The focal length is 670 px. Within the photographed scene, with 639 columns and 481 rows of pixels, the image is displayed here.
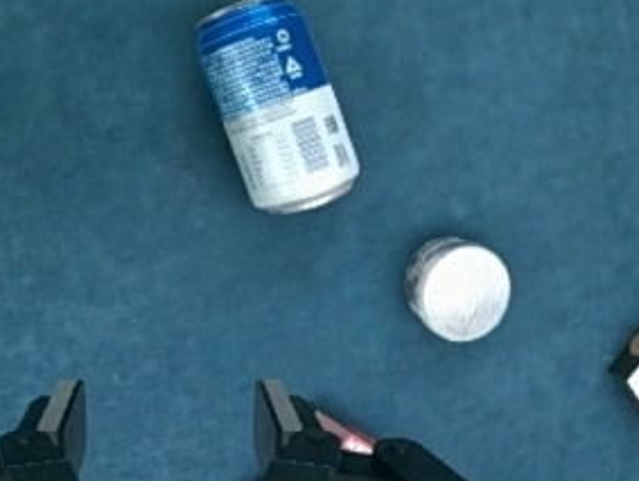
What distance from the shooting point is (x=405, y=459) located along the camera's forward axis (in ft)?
0.462

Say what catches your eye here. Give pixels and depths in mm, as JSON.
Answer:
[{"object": "drink can", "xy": [263, 114], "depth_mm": 344}]

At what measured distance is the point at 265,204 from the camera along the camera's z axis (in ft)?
1.198

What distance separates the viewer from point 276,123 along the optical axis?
0.345 m

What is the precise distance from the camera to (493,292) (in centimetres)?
41.4

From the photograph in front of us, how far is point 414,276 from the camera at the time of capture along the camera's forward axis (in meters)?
0.424

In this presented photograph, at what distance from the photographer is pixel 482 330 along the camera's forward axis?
0.417 m

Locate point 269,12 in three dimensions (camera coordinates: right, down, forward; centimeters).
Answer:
(-2.2, -11.8, 33.8)

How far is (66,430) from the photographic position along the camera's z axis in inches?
5.78

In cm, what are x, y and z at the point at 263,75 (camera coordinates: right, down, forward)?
(-2.7, -8.4, 33.9)

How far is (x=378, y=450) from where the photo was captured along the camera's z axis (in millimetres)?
145
